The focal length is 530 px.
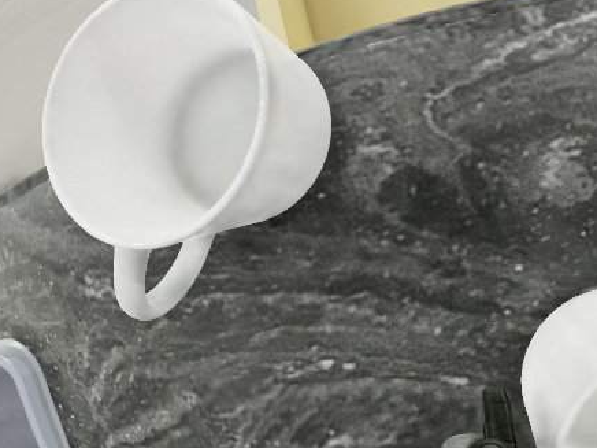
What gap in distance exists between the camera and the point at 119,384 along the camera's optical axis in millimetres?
265

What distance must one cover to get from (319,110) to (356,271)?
0.072 metres

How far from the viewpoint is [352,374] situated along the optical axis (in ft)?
0.748

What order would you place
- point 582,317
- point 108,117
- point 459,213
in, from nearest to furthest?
point 582,317, point 108,117, point 459,213

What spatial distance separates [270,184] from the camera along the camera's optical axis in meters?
0.163

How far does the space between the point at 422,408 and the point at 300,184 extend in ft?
0.368

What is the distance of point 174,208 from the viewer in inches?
8.18

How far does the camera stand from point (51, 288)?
10.75 inches

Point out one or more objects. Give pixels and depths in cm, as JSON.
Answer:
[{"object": "white mug", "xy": [133, 103], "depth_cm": 20.2}]

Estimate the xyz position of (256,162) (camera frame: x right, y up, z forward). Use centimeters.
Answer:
(-1.1, 1.6, 14.1)

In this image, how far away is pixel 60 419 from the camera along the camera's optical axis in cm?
28.1

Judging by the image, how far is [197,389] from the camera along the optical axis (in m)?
0.251

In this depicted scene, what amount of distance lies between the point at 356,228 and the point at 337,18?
214 millimetres

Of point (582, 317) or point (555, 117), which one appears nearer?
point (582, 317)

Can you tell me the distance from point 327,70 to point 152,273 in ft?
0.404

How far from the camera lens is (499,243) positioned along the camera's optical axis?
0.678 ft

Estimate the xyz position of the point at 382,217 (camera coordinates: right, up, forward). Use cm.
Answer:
(3.5, 0.3, 22.0)
